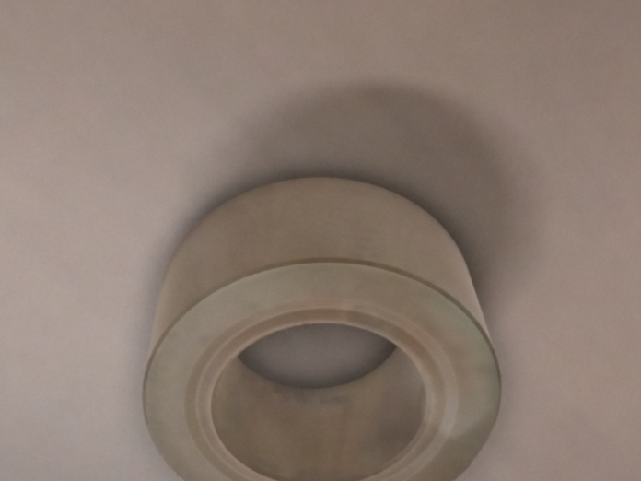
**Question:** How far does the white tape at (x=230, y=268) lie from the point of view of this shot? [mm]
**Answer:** Approximately 97 mm.

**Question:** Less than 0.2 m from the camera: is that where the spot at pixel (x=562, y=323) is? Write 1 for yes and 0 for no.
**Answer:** 1

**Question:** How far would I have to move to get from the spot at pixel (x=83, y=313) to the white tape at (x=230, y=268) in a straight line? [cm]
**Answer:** Approximately 3.3 cm.

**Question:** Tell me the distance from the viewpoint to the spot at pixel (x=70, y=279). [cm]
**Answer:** Approximately 11.8 cm.

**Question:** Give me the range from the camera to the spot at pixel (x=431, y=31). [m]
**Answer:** Approximately 0.103 m.

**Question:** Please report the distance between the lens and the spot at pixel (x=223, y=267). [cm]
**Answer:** Approximately 9.8 cm.

